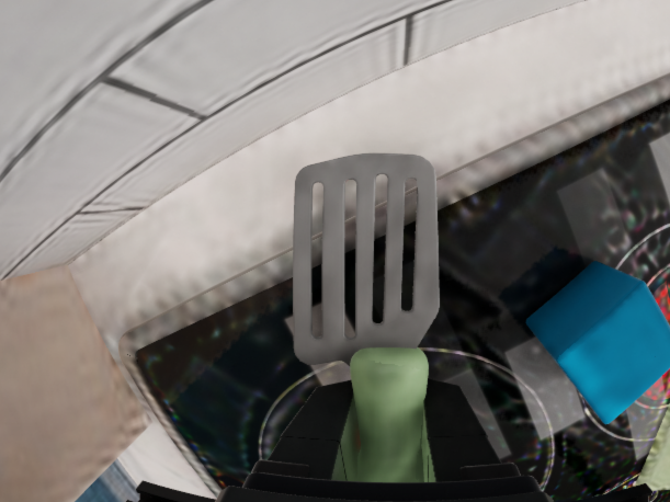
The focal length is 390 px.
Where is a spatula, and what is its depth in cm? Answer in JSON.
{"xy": [396, 387], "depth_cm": 7.8}
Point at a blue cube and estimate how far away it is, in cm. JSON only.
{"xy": [622, 358], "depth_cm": 8.5}
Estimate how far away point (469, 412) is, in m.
0.077
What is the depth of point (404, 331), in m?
0.085
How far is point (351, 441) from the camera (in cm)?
8.0
